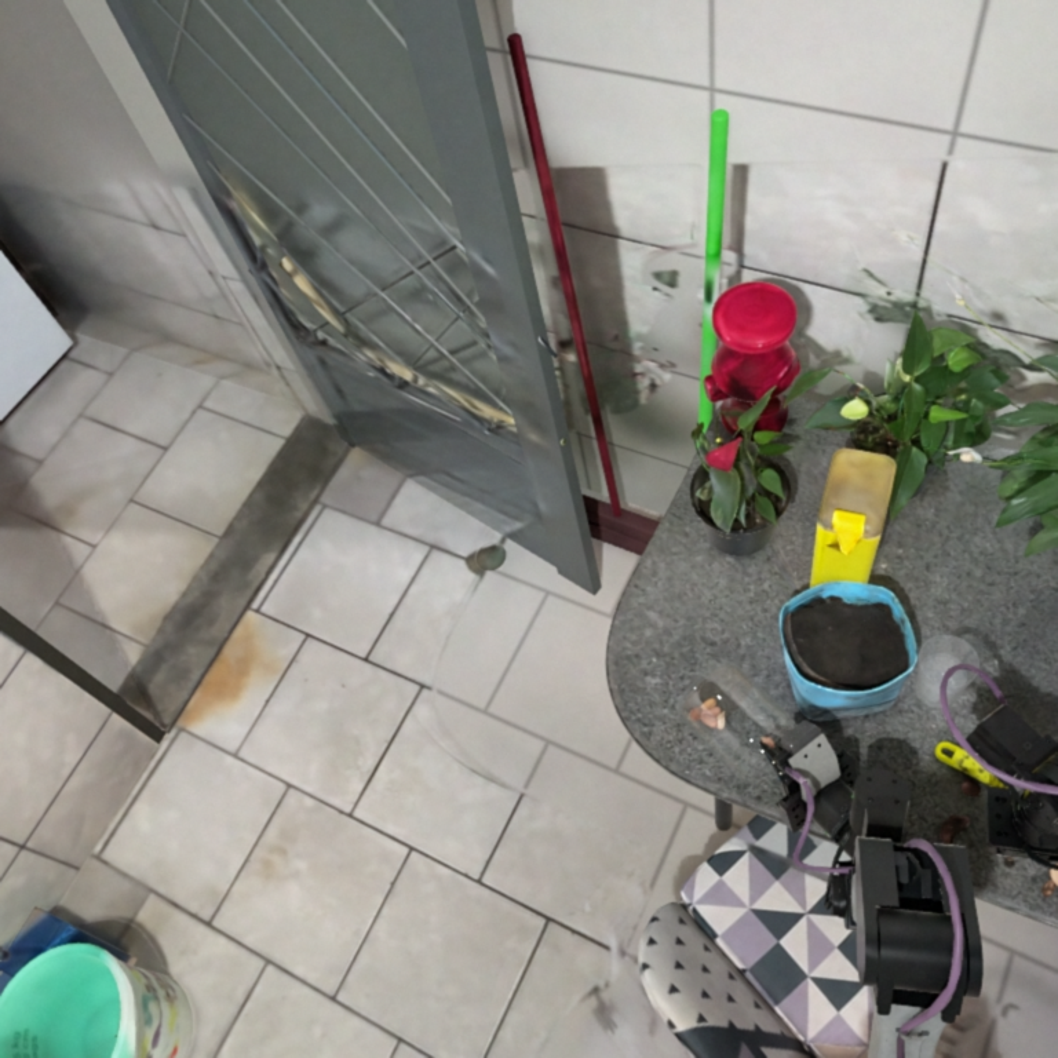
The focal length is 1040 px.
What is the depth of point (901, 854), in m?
0.910
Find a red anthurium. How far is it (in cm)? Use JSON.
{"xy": [726, 506], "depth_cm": 132.6}
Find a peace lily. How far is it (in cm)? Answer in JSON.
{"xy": [1033, 489], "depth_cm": 115.9}
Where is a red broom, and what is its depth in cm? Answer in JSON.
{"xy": [602, 524], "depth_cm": 237.1}
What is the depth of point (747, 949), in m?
1.520
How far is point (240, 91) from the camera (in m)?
1.622
